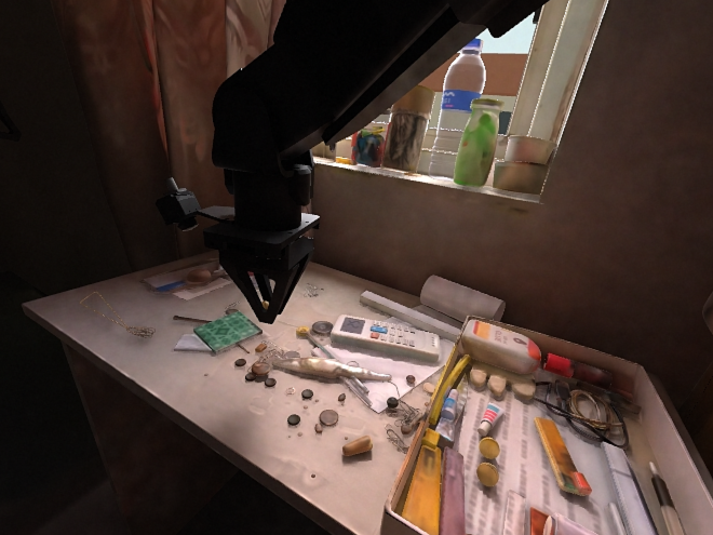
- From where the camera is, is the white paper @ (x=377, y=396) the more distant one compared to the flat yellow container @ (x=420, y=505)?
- yep
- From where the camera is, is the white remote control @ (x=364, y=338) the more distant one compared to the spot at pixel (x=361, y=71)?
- yep
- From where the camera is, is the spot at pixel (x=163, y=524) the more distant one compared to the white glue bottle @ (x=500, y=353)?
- yep
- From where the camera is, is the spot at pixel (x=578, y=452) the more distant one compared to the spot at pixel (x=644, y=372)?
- nope
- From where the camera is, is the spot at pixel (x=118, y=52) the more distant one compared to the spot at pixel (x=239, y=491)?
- nope
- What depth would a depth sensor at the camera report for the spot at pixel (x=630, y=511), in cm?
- Looks like 23.9 cm.
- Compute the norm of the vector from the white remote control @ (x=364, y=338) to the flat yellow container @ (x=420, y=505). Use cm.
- Approximately 21.0 cm.
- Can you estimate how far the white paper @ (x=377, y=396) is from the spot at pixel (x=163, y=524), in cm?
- They're about 77.1 cm apart.
